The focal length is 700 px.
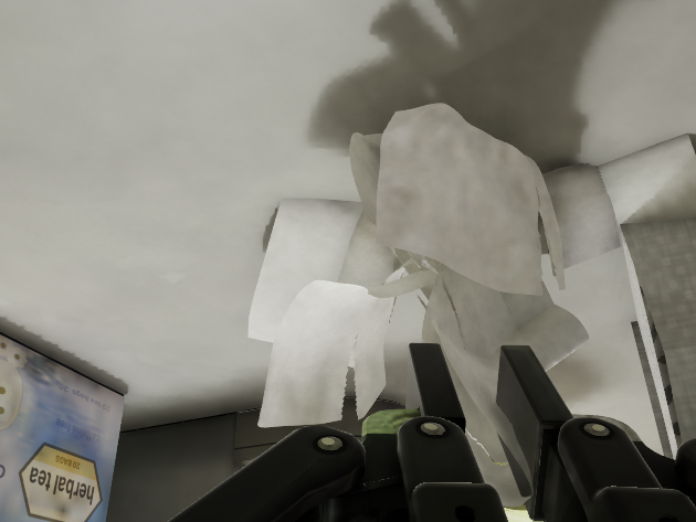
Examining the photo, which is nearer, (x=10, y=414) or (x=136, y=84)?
(x=136, y=84)

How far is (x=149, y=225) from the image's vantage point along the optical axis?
0.811 ft

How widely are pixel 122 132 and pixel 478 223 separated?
0.352 ft

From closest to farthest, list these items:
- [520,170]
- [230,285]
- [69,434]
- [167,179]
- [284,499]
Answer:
1. [284,499]
2. [520,170]
3. [167,179]
4. [230,285]
5. [69,434]

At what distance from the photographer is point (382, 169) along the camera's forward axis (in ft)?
0.496

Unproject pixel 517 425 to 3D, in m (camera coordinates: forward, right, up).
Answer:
(0.149, 0.036, -0.035)

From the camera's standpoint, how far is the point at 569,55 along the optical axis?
0.182m

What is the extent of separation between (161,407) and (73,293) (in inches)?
5.73

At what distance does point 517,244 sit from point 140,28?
0.356ft

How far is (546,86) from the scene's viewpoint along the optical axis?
19.1 centimetres

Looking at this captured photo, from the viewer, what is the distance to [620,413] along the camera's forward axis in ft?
1.417

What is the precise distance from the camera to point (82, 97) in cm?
19.2

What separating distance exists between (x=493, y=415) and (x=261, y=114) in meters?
0.105

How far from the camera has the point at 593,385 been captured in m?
0.390

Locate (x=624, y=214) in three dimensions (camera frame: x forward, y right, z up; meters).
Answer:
(0.221, 0.086, 0.014)

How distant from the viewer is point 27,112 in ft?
0.644

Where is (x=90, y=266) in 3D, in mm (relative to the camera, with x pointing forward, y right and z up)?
(271, -100, -2)

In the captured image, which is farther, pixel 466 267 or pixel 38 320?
pixel 38 320

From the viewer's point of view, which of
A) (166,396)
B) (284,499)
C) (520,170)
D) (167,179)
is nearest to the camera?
(284,499)

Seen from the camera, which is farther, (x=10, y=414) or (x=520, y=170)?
(x=10, y=414)

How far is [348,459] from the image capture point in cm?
11.5

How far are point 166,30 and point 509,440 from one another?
0.125m
